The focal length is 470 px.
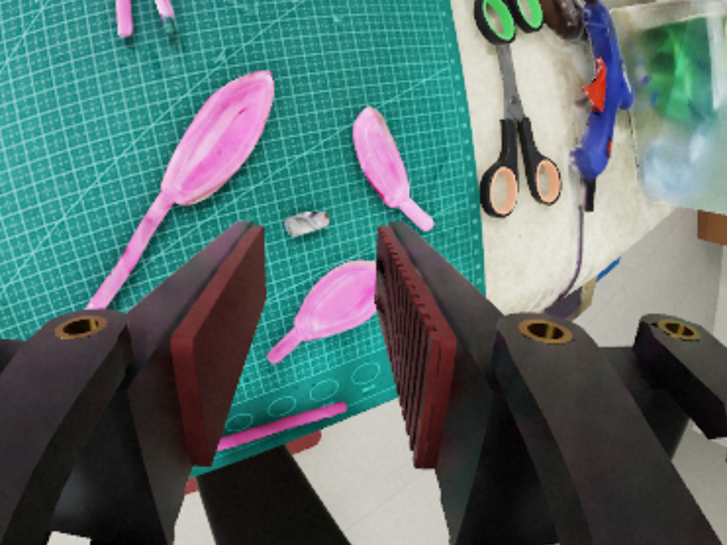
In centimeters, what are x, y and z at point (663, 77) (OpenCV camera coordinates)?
(24.9, -16.3, 30.7)

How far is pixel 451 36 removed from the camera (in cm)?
25.3

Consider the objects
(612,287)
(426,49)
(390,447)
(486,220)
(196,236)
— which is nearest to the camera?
(196,236)

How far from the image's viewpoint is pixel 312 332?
0.242m

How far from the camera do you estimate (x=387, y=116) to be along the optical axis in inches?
9.65

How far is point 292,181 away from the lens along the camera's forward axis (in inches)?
8.98

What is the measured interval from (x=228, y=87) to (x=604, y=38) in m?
0.265

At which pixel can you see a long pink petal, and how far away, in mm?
[238,124], 203 mm

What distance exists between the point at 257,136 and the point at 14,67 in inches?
4.76

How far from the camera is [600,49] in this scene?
11.39 inches

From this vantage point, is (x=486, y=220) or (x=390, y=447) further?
(x=390, y=447)

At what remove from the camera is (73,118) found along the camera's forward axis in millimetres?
171

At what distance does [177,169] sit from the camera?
0.190 meters

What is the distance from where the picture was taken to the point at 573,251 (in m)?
0.353

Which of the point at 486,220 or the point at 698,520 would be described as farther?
the point at 486,220

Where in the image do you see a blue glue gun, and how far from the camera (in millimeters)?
(600, 30), 274 millimeters

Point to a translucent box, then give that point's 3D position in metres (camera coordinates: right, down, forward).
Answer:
[677,85], at (0.257, -0.155, 0.300)

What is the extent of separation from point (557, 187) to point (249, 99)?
0.724ft

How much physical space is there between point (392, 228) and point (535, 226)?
241 mm

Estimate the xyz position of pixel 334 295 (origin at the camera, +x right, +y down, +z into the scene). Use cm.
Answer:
(-1.6, 1.2, 24.7)
